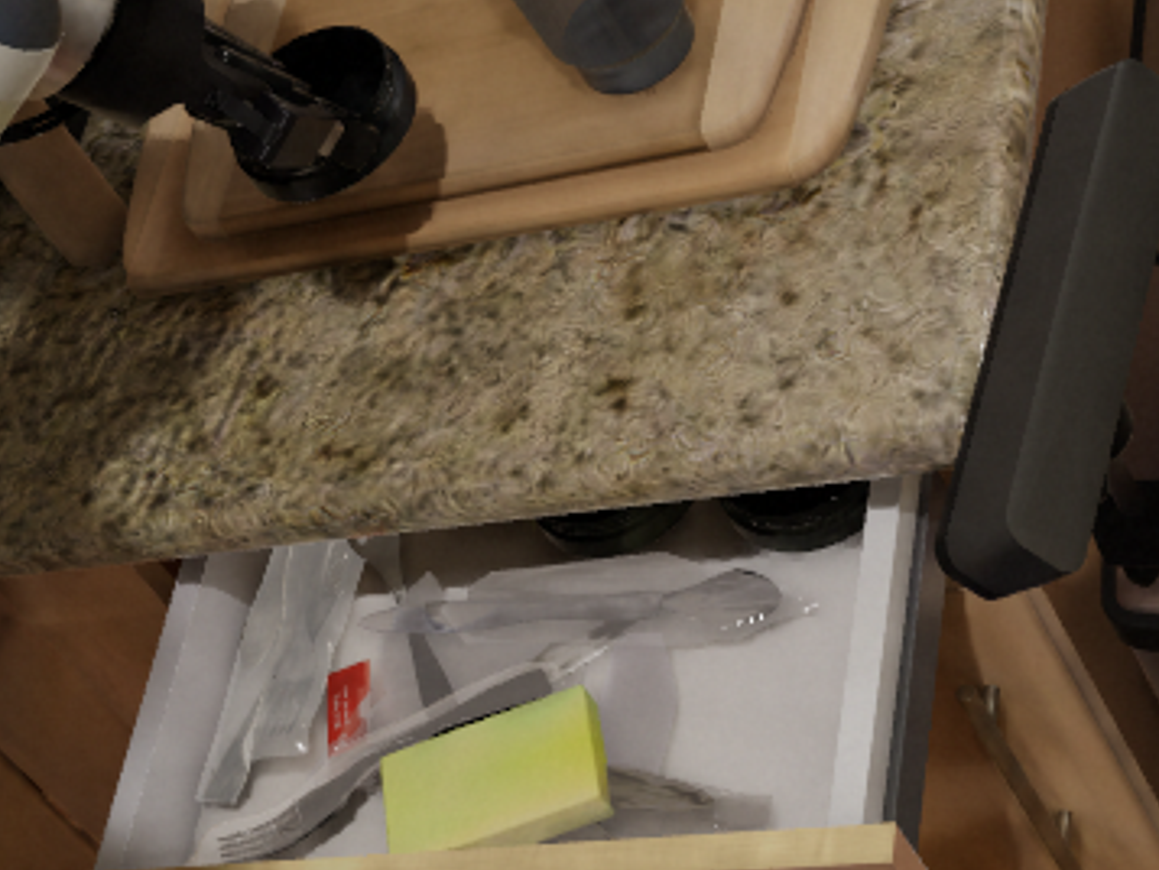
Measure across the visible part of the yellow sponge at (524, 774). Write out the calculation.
True span ≈ 11.5 cm
Endpoints: (386, 825), (603, 746)
Span in the image = √((603 − 386)² + (825 − 746)²) = 231 px
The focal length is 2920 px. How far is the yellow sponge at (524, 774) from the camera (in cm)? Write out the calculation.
Depth = focal length × true span / span in the image = 2920 × 11.5 / 231 = 145.4 cm
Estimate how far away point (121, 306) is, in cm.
162.8
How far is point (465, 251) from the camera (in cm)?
152.2
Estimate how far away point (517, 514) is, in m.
1.422
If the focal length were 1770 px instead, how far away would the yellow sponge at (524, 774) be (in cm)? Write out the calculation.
Depth = focal length × true span / span in the image = 1770 × 11.5 / 231 = 88.1 cm
